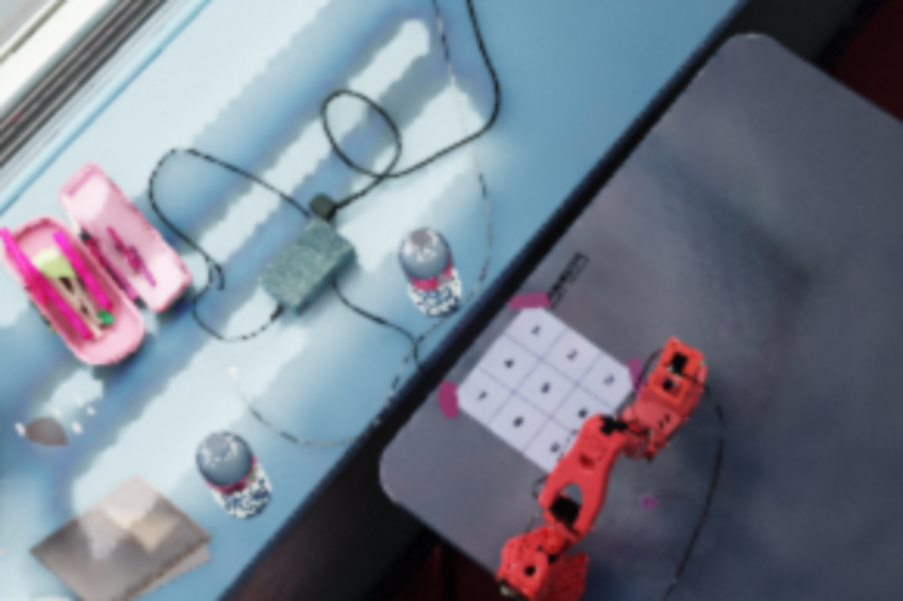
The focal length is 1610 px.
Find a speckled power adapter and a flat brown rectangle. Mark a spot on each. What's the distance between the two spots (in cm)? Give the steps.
Speckled power adapter: pixel (291, 284), depth ≈ 212.1 cm
Flat brown rectangle: pixel (113, 549), depth ≈ 201.8 cm
Difference in the image plane ≈ 39.5 cm
Depth difference = 212.1 - 201.8 = 10.3 cm
Straight-line distance = √(difference in the image plane² + depth difference²) = √(39.5² + 10.3²) = 40.8 cm
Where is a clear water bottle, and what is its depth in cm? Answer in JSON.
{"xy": [437, 291], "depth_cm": 207.3}
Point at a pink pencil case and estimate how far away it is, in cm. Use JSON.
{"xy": [98, 216], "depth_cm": 216.3}
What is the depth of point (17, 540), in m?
2.02
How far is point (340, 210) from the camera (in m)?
2.21
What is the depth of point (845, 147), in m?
2.23
